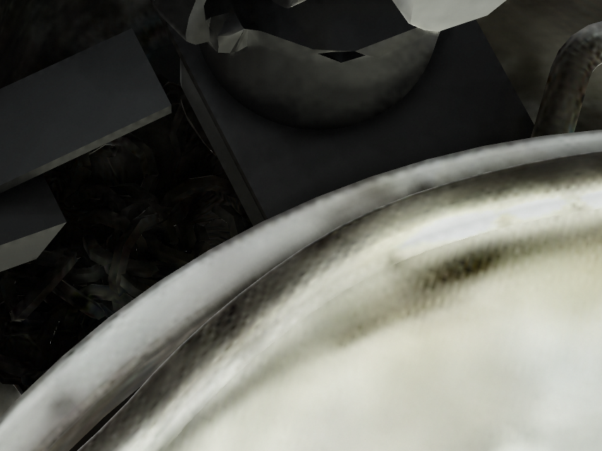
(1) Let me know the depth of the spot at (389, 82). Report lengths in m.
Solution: 0.460 meters
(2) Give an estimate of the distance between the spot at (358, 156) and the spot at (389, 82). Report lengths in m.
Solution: 0.026 meters
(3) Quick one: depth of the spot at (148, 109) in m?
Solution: 0.466 meters
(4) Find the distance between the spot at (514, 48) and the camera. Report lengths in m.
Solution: 0.622 meters
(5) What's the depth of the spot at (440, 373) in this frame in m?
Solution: 0.425 meters
